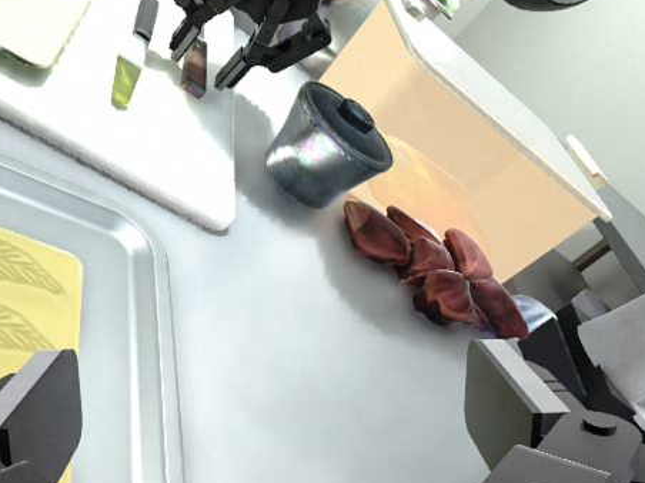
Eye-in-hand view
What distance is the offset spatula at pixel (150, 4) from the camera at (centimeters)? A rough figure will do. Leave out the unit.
58
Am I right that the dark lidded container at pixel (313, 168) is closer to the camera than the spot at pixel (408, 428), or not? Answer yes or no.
No.
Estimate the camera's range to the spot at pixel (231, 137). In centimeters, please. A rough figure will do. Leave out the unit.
54
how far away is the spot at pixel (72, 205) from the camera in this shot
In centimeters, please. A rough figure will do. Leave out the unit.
37
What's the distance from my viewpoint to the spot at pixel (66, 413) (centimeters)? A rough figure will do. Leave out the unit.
13
